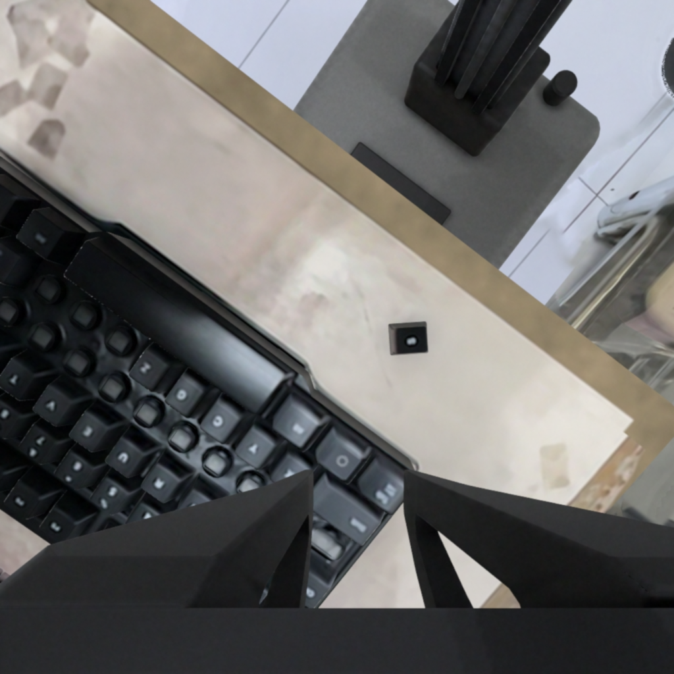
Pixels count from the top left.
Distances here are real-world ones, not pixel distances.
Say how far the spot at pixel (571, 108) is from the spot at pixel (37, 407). 0.776m
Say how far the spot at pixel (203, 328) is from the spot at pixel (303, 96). 0.586m
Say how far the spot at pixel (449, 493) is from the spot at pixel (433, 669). 0.046m
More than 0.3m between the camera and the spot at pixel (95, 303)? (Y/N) N
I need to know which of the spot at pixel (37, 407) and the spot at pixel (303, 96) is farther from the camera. The spot at pixel (303, 96)
